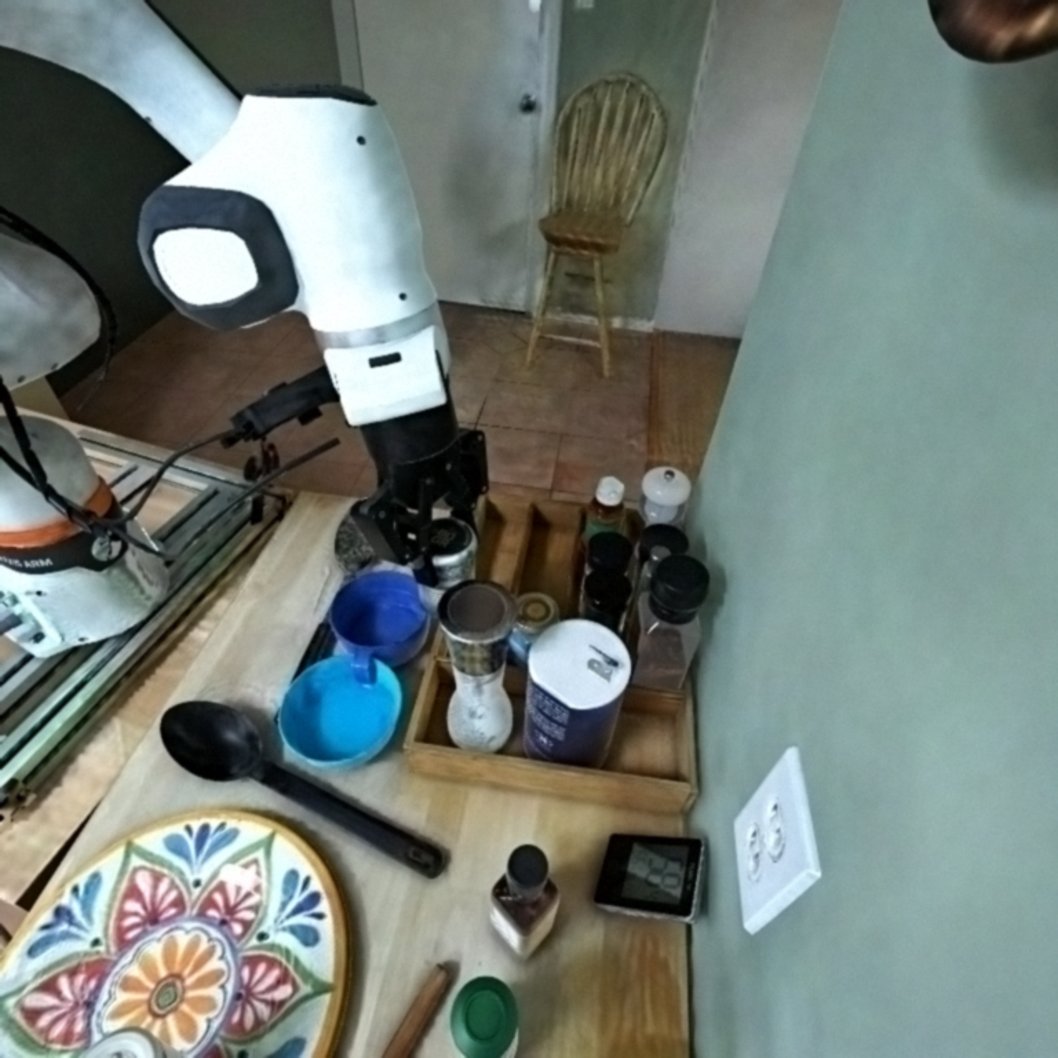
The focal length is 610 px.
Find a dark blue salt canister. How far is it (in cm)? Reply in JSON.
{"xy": [586, 699], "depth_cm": 48.6}
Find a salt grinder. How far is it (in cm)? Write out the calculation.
Pixel: (488, 728)
Endpoints: (449, 707), (511, 707)
Span in pixels = 511 − 449 = 62 px
True span ≈ 5.8 cm
Depth = focal length × true span ÷ span in pixels = 610 × 5.8 ÷ 62 = 57.1 cm
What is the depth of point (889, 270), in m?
0.32
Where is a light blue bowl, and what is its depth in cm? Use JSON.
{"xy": [320, 706], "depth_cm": 63.0}
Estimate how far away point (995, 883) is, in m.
0.19
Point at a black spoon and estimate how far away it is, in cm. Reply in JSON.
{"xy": [218, 758], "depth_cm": 58.9}
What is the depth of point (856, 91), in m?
0.40
